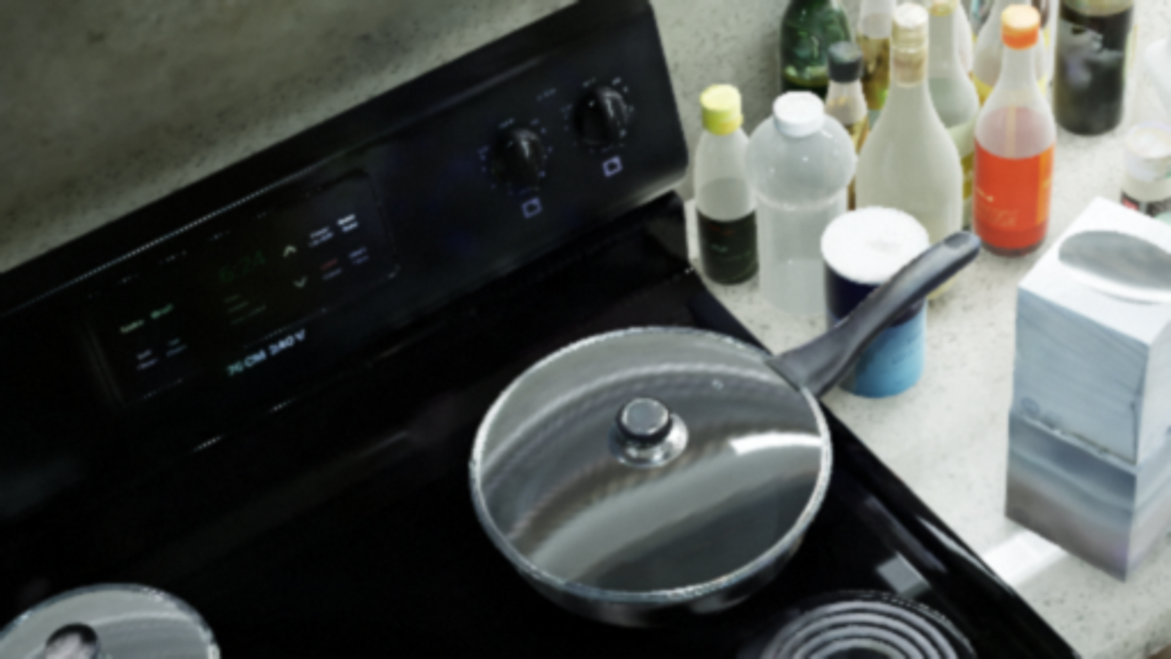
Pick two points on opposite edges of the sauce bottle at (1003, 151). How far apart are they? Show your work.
Real span ≈ 6.6 cm
Opposite edges: (974, 150), (1053, 153)
Apparent span = √((1053 - 974)² + (153 - 150)²) = 79 px
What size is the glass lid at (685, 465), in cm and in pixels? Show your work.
Real span ≈ 27.0 cm
Opposite edges: (469, 465), (830, 465)
Apparent span = 830 - 469 = 361 px
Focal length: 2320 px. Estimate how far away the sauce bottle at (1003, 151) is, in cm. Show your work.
Distance = focal length × real span / apparent span = 2320 × 6.6 / 79 = 193.8 cm
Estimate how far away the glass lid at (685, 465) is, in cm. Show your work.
Distance = focal length × real span / apparent span = 2320 × 27.0 / 361 = 173.5 cm
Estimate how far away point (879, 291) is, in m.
1.801
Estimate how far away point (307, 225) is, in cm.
170.2
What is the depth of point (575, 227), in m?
1.832
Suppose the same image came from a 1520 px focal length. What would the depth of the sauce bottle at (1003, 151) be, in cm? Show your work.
Distance = focal length × real span / apparent span = 1520 × 6.6 / 79 = 127.0 cm
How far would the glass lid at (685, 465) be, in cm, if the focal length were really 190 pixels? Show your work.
Distance = focal length × real span / apparent span = 190 × 27.0 / 361 = 14.2 cm
